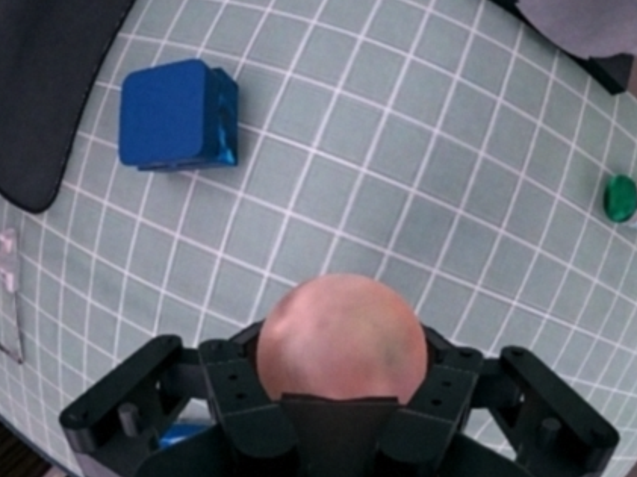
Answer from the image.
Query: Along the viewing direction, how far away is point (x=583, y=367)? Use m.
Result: ~0.239 metres
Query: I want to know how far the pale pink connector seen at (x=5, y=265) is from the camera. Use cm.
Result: ~24.9 centimetres
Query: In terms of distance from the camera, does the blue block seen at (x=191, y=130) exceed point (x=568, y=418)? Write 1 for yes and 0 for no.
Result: 1
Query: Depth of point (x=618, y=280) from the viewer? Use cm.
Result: ~22.6 centimetres
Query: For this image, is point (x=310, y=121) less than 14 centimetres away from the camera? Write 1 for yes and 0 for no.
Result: 0
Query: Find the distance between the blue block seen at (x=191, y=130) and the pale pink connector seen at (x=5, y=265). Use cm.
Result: ~28.4 centimetres
